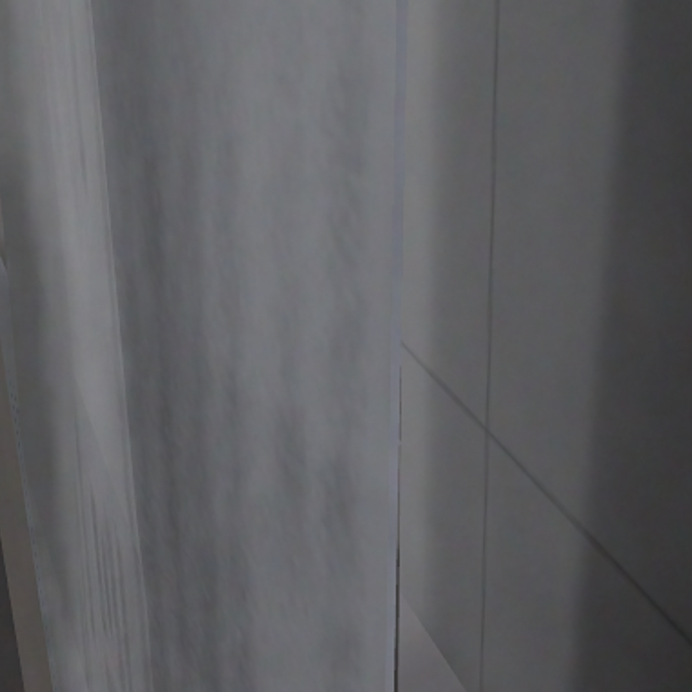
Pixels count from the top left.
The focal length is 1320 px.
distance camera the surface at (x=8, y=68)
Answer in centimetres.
16.6 cm
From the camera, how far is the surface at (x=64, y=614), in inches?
7.7 in
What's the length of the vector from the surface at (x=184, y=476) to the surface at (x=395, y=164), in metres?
0.040 m
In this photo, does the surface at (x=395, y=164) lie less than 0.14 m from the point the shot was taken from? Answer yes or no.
yes
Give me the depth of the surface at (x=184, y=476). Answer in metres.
0.096 m
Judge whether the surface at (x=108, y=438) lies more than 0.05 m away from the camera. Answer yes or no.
yes
